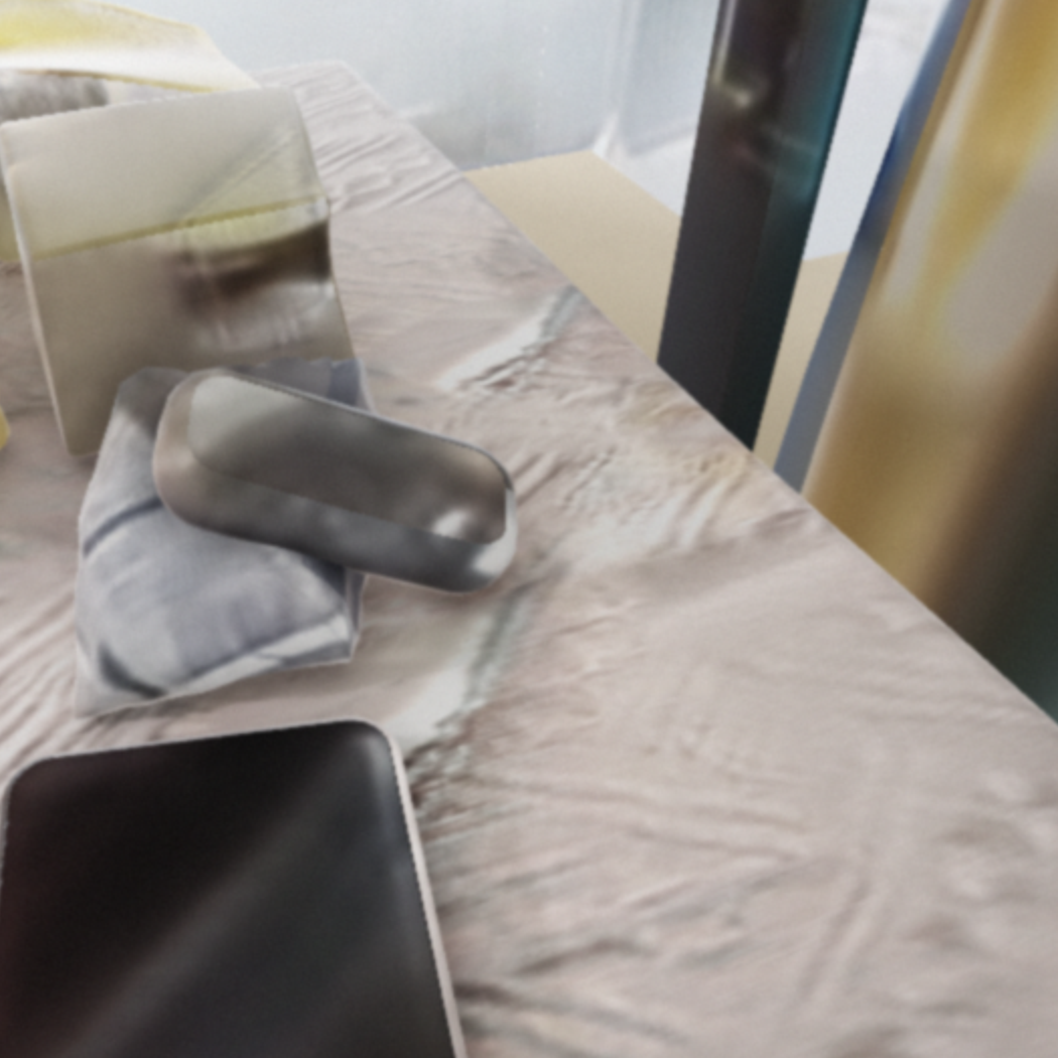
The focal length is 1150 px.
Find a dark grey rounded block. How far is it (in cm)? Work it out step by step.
Position in the image: (244, 478)
Endpoints: (157, 433), (515, 535)
Apparent size = √((515 - 157)² + (535 - 433)²) = 372 px
Real size ≈ 8.4 cm
Distance = focal length × real size / apparent size = 1150 × 8.4 / 372 = 26.0 cm
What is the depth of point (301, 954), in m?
0.195
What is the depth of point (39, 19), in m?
0.425
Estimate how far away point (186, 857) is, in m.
0.209
